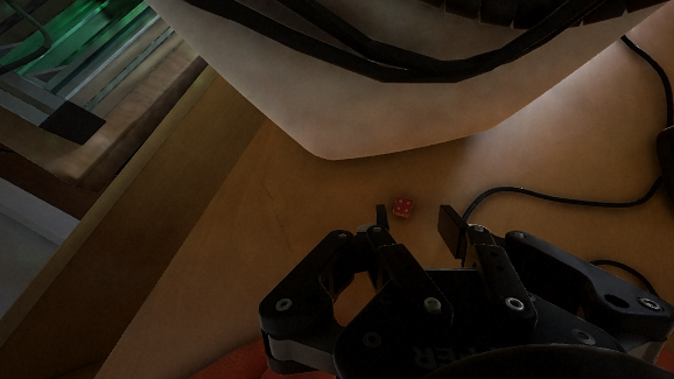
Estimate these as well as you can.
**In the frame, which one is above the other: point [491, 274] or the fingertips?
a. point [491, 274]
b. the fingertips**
b

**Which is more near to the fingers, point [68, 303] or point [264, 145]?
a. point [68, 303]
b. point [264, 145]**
b

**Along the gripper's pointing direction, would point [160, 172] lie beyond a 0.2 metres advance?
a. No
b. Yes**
a

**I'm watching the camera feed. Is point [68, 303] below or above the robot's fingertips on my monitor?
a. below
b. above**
a

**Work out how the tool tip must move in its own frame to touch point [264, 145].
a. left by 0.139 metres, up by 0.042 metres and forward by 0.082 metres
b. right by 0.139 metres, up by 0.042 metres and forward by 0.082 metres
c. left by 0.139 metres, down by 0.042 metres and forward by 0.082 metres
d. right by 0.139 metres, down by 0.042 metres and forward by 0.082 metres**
a

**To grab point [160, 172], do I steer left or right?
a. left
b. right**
a

